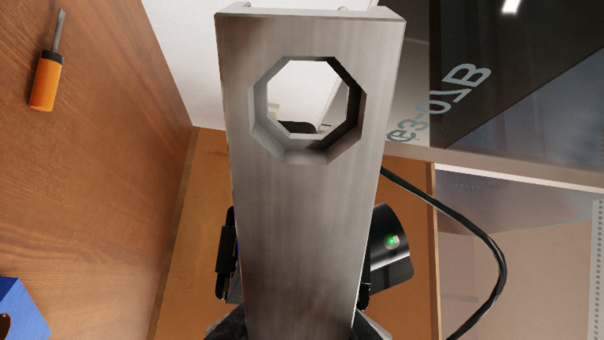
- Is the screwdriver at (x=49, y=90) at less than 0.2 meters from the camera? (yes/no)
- No.
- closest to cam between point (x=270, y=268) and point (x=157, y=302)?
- Point (x=270, y=268).
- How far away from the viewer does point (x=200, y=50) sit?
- 0.674 meters.
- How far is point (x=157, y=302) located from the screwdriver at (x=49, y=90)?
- 0.707 meters.
